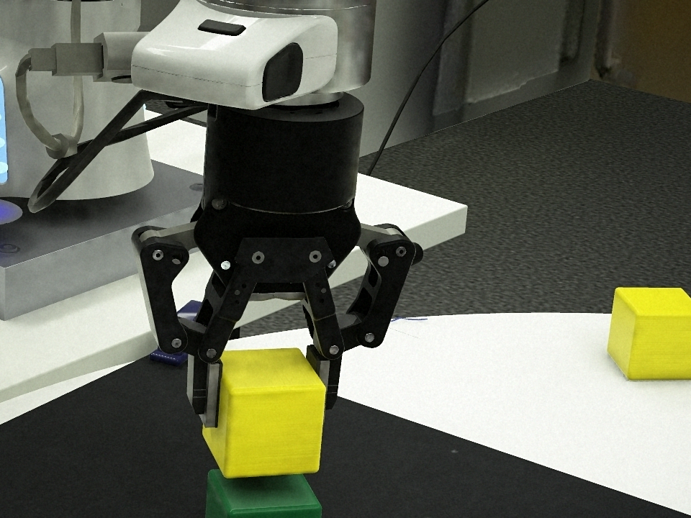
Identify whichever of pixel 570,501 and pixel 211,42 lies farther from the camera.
pixel 570,501
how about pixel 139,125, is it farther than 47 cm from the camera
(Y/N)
Y
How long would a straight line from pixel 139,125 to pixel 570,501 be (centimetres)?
around 32.7 cm
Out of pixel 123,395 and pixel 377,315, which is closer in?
pixel 377,315
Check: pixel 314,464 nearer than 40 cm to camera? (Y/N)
N
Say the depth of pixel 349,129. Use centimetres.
around 90.2 cm
